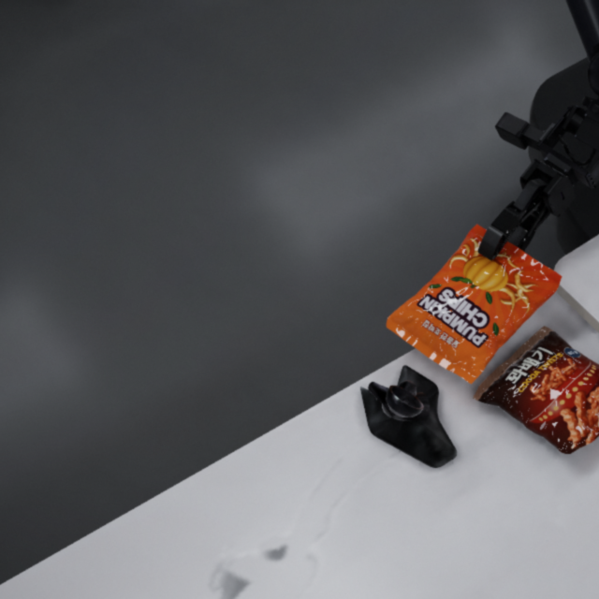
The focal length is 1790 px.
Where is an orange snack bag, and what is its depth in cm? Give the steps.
Location: (455, 338)
Opposite edges: (425, 355), (521, 249)
Size in pixels = √((521 - 425)² + (355 - 249)²) = 143 px
Real size ≈ 21.4 cm
Distance = focal length · real size / size in pixels = 1790 · 21.4 / 143 = 267.9 cm
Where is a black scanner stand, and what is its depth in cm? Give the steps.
Location: (387, 415)
Opposite edges: (370, 431), (437, 411)
Size in pixels = √((437 - 370)² + (431 - 411)²) = 70 px
Real size ≈ 10.0 cm
Distance = focal length · real size / size in pixels = 1790 · 10.0 / 70 = 255.7 cm
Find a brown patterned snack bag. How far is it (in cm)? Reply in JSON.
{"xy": [531, 381], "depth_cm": 255.6}
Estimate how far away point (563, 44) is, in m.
4.09
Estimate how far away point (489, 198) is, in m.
3.80
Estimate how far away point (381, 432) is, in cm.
256.2
